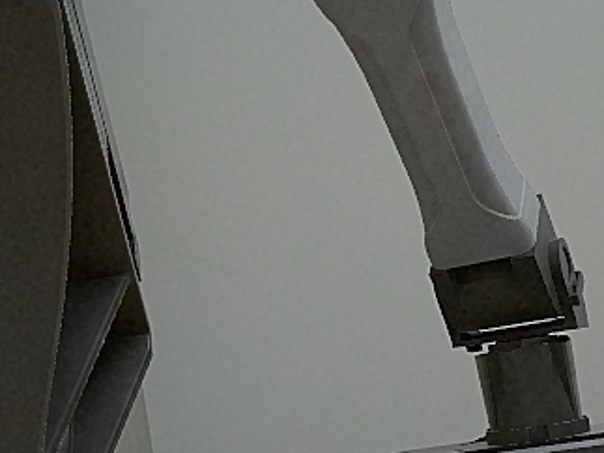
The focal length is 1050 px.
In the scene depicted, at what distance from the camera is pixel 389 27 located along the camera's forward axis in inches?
21.56

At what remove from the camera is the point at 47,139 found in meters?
0.17

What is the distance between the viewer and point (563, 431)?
24.93 inches

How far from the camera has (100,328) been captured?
0.685ft

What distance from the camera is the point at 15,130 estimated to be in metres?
0.17

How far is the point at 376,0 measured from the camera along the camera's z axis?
0.54 m
